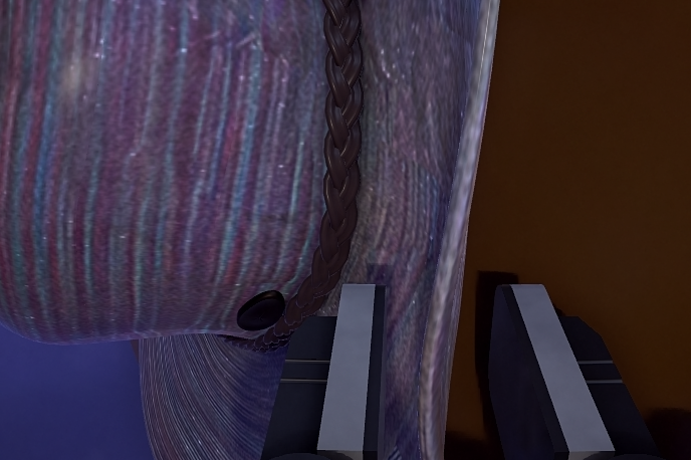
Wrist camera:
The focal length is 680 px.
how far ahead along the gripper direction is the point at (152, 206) about 5 centimetres
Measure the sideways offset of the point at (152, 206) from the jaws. left by 6 centimetres
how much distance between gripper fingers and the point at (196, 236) about 8 centimetres
